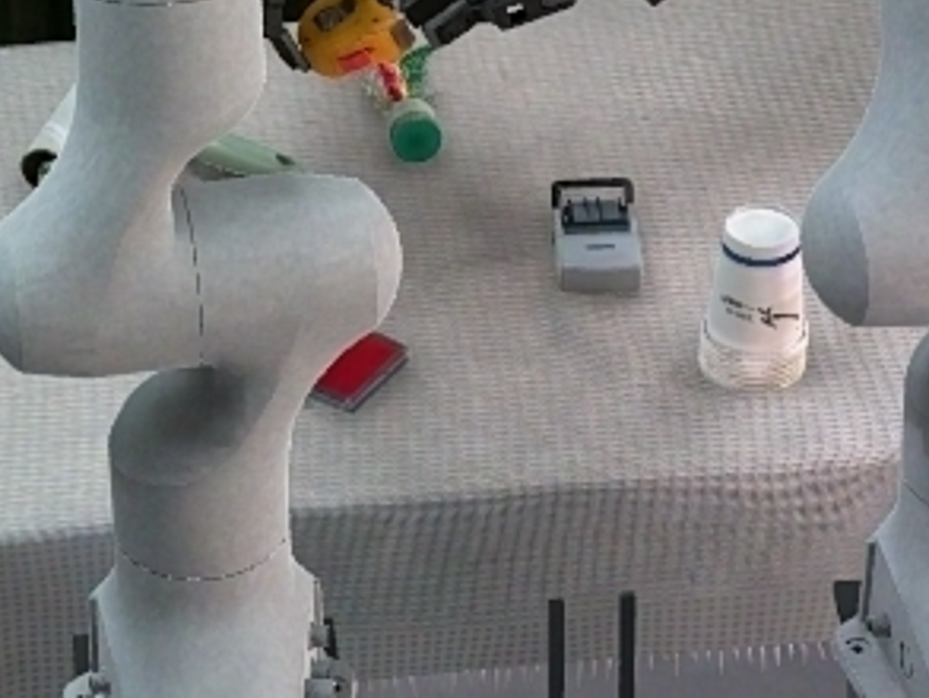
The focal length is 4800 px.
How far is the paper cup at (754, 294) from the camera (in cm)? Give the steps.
True size ≈ 10.9 cm
Edges: (754, 203), (754, 360)
Size in pixels = 360 - 203 = 157 px
Distance = focal length × true size / size in pixels = 4800 × 10.9 / 157 = 333.2 cm
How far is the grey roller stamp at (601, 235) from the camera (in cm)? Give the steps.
True size ≈ 6.1 cm
Edges: (552, 241), (636, 231)
Size in pixels = √((636 - 552)² + (241 - 231)²) = 85 px
Distance = focal length × true size / size in pixels = 4800 × 6.1 / 85 = 344.5 cm
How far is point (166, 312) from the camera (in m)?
2.842
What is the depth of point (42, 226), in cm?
284.0
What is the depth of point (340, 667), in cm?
308.6
